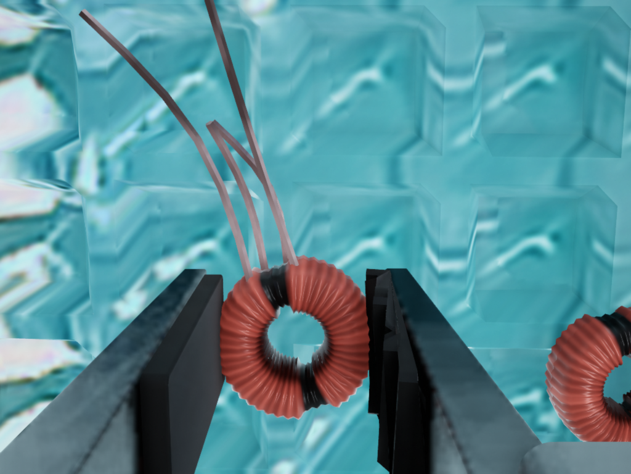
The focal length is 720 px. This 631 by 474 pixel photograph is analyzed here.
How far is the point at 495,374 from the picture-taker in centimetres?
15.5

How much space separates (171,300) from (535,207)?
81mm

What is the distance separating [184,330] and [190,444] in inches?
0.57

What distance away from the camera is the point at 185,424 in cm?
8.8

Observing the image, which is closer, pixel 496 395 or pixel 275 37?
pixel 496 395

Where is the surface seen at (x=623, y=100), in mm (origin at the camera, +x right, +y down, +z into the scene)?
(57, -25, 134)

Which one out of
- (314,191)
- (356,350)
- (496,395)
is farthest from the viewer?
(314,191)

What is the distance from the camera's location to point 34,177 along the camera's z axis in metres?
0.136

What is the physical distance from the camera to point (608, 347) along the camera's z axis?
0.130 meters

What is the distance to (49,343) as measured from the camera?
0.153 meters

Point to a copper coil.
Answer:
(271, 385)

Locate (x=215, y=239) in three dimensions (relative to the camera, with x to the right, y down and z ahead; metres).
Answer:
(-0.021, 0.000, 0.150)

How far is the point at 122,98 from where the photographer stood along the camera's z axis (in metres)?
0.137

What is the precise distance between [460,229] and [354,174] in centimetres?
2.3

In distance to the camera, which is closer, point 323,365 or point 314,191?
point 323,365

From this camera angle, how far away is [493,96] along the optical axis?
5.66 inches

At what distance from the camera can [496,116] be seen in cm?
14.4
